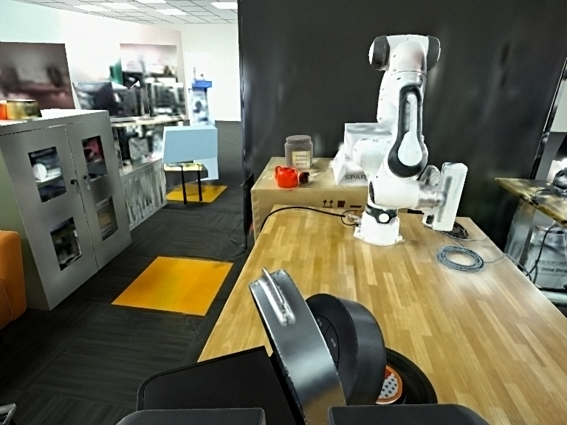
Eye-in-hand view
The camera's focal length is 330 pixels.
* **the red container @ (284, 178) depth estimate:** 1.61 m
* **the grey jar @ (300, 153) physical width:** 0.16 m
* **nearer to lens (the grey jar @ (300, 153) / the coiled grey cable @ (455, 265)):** the coiled grey cable
